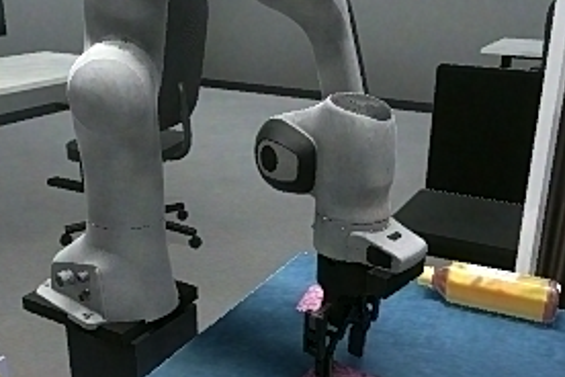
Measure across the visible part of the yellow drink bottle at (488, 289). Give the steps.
Real size ~ 18.7 cm
Edges: (432, 278), (558, 303)
Size in the image = sqrt((558 - 432)**2 + (303 - 278)**2) = 128 px
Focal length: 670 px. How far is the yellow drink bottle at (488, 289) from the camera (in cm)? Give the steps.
Distance = focal length * real size / size in the image = 670 * 18.7 / 128 = 97.9 cm
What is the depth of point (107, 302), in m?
0.945
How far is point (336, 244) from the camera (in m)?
0.757
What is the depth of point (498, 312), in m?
1.032
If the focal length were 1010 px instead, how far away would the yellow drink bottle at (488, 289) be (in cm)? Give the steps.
Distance = focal length * real size / size in the image = 1010 * 18.7 / 128 = 147.6 cm
